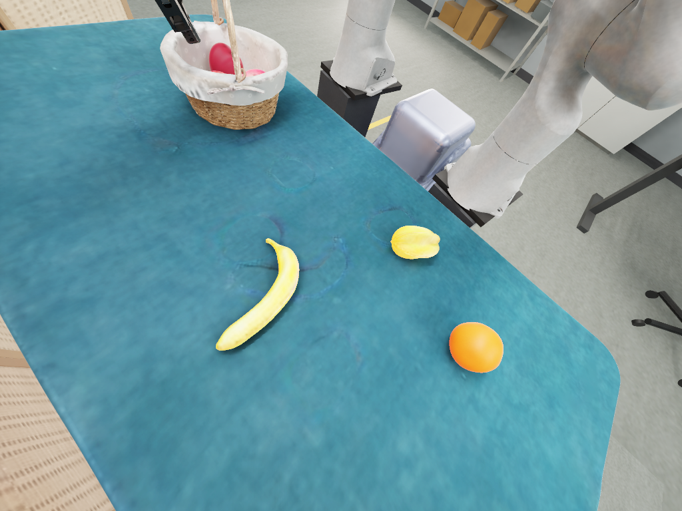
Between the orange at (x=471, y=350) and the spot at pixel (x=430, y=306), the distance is 10.5 cm.
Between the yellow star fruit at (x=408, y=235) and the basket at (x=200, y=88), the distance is 47.1 cm.
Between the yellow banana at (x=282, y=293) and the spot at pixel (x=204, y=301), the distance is 11.8 cm.
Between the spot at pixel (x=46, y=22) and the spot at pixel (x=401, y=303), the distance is 126.4 cm.
